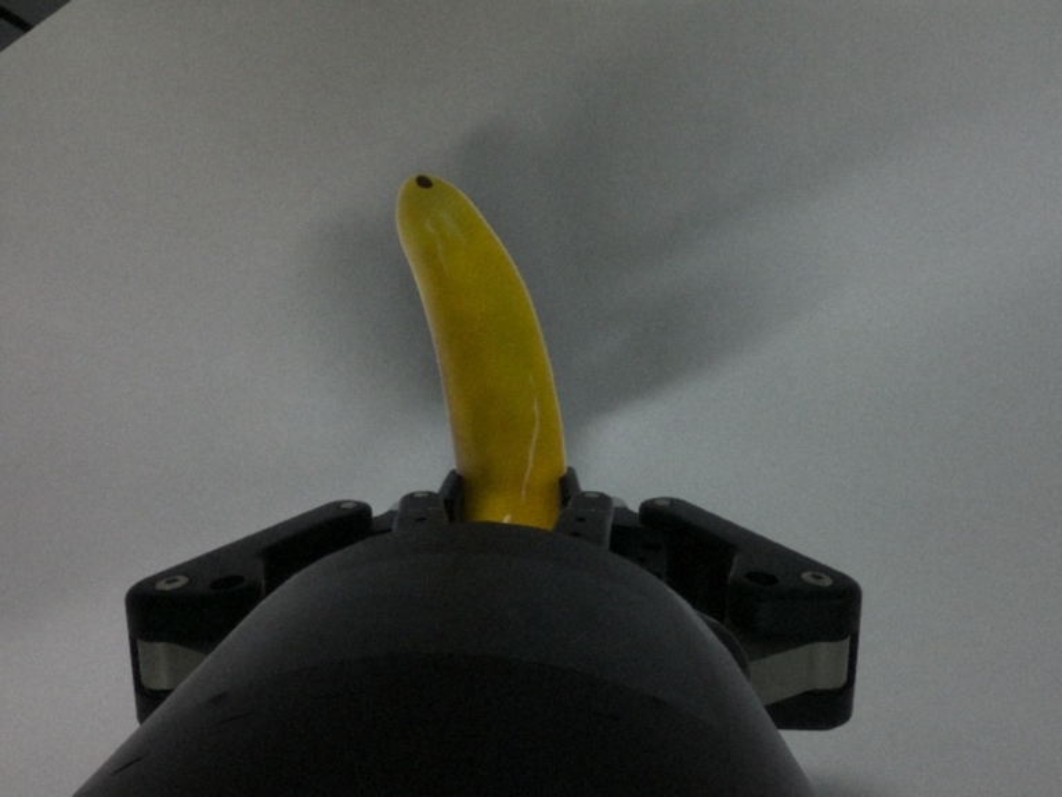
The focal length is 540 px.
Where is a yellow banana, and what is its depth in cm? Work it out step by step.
Position in the image: (465, 289)
Opposite edges: (438, 362), (543, 338)
Size in pixels = √((543 − 438)² + (362 − 338)²) = 108 px
Physical size ≈ 3.5 cm
Distance from the camera = focal length × physical size ÷ size in pixels = 540 × 3.5 ÷ 108 = 17.5 cm
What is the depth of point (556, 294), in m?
0.220
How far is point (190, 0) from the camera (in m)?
0.199
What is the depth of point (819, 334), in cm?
22.1
